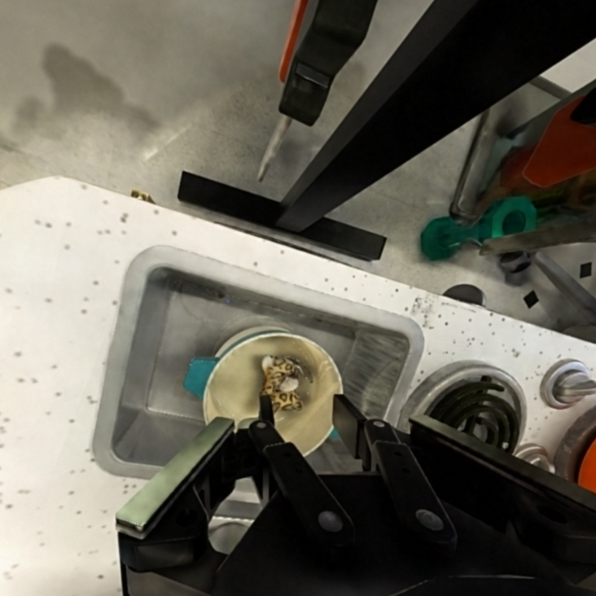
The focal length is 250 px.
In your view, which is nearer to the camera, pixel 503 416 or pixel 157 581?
pixel 157 581

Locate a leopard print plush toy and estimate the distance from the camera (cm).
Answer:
[273,370], 23.8 cm

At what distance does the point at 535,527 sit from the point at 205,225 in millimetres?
205

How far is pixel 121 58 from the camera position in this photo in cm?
62.9

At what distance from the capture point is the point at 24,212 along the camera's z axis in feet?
0.460

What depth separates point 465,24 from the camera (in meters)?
0.216

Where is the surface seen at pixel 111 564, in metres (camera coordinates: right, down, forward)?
(-0.163, 0.232, 0.156)

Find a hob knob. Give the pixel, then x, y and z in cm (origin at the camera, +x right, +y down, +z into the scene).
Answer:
[571, 390], at (24.9, 9.7, 28.8)

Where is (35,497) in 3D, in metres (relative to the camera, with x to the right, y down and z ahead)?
(-0.207, 0.157, 0.137)

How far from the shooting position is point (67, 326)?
0.148m

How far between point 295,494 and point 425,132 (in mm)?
350

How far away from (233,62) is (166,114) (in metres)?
0.217

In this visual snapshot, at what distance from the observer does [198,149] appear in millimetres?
694

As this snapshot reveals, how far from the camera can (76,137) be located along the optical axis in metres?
0.591

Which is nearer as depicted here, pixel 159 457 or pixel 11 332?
pixel 11 332

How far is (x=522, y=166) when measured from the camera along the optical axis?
34.36 inches

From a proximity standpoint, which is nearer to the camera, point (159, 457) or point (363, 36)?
point (363, 36)

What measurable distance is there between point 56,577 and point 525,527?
1.056ft

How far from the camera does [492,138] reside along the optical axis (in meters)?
0.997
